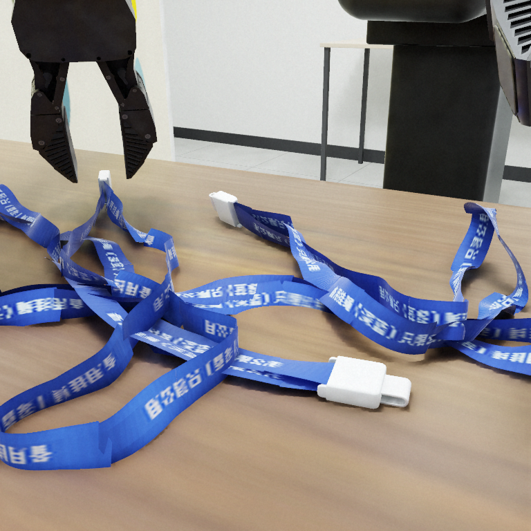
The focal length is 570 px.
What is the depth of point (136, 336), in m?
0.29
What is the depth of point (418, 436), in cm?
24.0
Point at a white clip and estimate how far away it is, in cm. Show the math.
Position in the image: (358, 377)
Opposite edges: (329, 377), (409, 392)
Apparent size = sqrt((409 - 329)**2 + (392 - 377)**2) = 81 px
Physical size ~ 3.7 cm
Depth = focal length * physical size / apparent size = 570 * 3.7 / 81 = 26.0 cm
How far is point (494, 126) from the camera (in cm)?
77.1
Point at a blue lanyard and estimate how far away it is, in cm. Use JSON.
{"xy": [67, 448], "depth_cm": 22.5}
